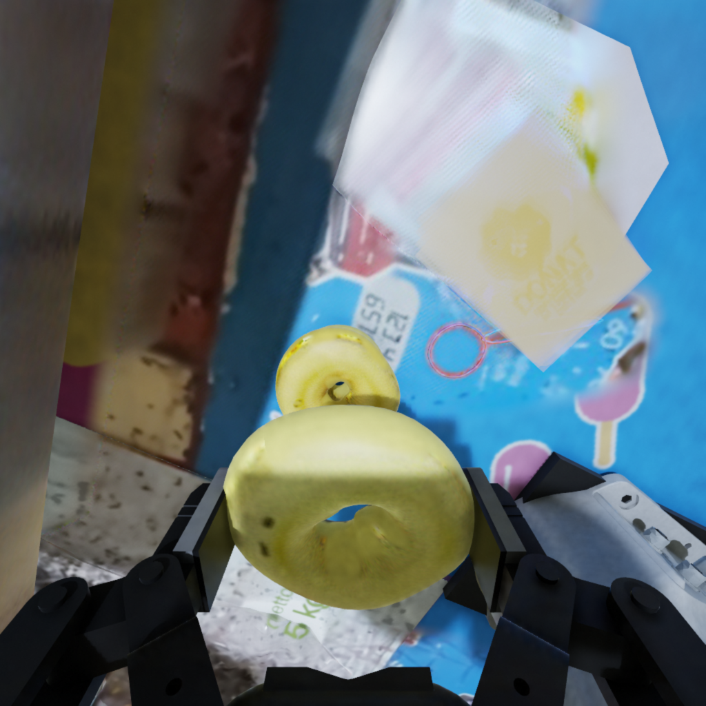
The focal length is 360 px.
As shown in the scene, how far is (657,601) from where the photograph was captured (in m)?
0.078

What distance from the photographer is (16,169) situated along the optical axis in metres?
0.076

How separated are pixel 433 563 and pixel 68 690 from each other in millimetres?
94

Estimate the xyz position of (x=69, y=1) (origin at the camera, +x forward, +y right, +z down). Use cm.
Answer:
(7.5, -5.9, -7.3)

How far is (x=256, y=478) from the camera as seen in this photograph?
0.105 meters

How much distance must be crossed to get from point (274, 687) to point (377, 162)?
24.6 centimetres

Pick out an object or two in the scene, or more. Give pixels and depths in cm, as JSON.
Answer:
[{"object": "yellow donut", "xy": [367, 568], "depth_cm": 11.9}]

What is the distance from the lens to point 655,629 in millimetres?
74

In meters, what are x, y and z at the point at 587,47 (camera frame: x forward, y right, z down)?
(0.210, 0.136, -0.177)

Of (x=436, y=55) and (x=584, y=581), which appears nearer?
(x=584, y=581)

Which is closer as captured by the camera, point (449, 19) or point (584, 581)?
point (584, 581)

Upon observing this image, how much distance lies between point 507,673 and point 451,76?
26.7cm

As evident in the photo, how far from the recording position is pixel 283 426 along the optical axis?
0.349 feet

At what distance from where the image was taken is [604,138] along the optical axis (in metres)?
0.224

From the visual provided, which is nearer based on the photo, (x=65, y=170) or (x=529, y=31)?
(x=65, y=170)

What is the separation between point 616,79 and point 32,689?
343 millimetres

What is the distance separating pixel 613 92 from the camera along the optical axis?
216 millimetres

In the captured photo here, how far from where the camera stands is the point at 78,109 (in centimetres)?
8.7
